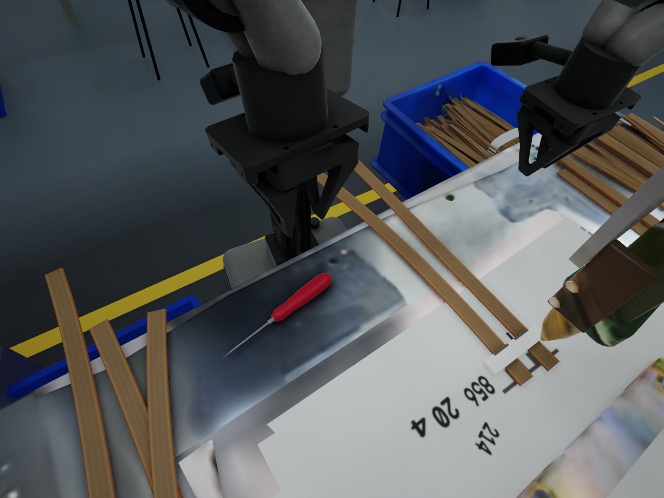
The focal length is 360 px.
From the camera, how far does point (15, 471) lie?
284 millimetres

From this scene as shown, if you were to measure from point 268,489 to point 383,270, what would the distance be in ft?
0.751

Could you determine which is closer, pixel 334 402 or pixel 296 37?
pixel 296 37

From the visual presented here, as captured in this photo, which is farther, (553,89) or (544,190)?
(544,190)

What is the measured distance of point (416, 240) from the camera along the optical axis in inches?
16.93

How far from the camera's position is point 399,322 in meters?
0.368

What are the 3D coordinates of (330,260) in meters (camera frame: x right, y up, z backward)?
(-0.002, -0.013, -0.409)

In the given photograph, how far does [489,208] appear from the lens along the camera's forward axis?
0.464 meters

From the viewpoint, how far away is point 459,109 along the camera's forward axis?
3.579 feet

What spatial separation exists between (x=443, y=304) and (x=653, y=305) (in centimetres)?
18.2

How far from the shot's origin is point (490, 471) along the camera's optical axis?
0.294m

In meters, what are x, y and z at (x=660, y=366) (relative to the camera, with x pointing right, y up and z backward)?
(0.309, -0.110, -0.342)

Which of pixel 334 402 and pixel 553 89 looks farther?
pixel 553 89

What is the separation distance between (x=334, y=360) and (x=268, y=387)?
6.4 cm

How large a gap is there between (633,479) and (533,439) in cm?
7.9

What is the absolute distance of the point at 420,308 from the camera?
37.8 centimetres

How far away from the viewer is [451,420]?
0.315m
